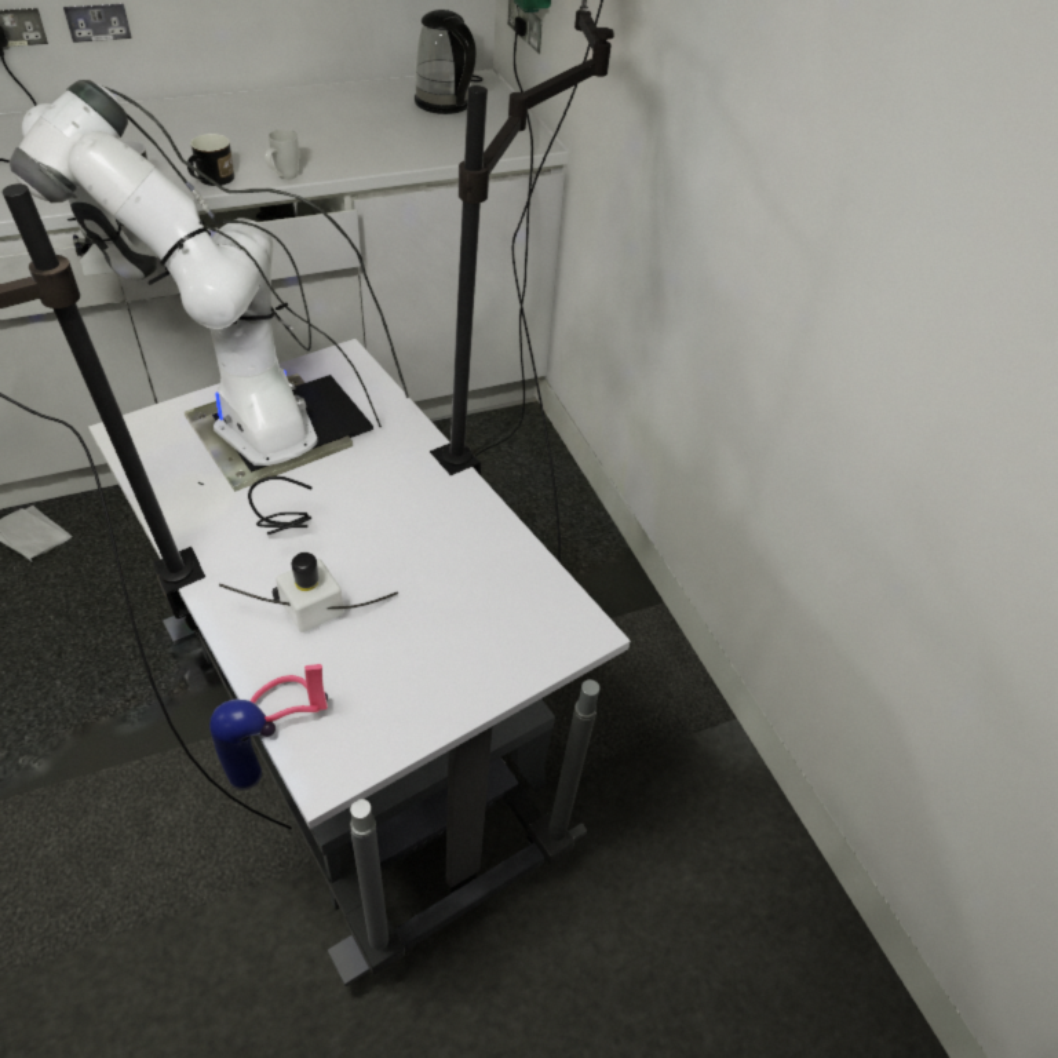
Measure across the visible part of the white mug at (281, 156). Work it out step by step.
Real size ≈ 11.7 cm
Endpoints: (281, 129), (281, 178)
Size in pixels = 178 - 129 = 49 px
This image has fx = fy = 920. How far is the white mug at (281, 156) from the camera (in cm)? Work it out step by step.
Distance = focal length · real size / size in pixels = 920 · 11.7 / 49 = 219.7 cm
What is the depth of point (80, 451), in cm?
259.3
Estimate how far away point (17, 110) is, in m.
2.456
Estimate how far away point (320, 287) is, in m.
2.521
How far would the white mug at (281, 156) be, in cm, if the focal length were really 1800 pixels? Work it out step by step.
Distance = focal length · real size / size in pixels = 1800 · 11.7 / 49 = 429.8 cm
